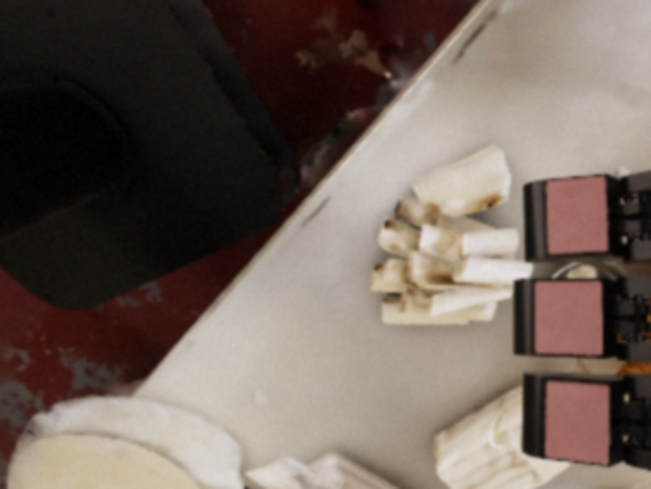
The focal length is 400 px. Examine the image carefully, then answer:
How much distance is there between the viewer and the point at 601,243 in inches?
4.06

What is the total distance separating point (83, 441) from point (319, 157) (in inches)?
33.90

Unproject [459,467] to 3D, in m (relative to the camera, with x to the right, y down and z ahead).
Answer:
(0.134, 0.219, 0.343)

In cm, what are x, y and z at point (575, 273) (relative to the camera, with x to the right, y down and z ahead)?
(19.8, 2.3, 26.8)

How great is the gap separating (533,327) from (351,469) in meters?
0.364

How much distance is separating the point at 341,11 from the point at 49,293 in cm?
83.6

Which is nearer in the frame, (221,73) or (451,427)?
(451,427)

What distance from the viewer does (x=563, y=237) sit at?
0.109 metres

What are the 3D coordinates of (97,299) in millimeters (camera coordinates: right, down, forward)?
(-393, 124, 935)

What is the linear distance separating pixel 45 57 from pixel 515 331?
82.2cm

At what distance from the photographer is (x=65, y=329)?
151.9cm

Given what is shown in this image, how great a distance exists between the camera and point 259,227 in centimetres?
81.4

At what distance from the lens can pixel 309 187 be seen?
1.190 m

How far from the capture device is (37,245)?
903 millimetres

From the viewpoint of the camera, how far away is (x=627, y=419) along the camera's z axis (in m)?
0.098

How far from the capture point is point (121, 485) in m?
0.443

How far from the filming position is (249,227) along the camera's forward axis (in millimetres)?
817

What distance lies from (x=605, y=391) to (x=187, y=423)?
1.324 ft

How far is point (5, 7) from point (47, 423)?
59.1cm
